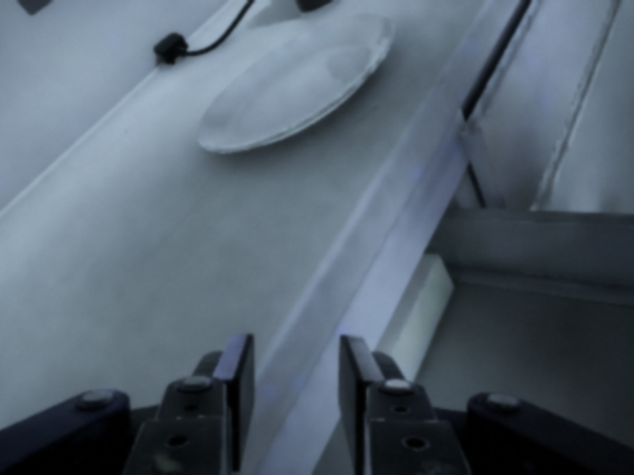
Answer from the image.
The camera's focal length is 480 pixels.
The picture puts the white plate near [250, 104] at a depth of 450 mm.
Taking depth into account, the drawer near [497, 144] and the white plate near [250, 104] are 226 mm apart.
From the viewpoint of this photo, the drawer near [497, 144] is 415 mm away.
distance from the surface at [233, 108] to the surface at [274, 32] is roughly 204 mm
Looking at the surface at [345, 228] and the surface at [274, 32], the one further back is the surface at [274, 32].
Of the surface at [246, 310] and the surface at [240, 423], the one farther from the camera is the surface at [246, 310].
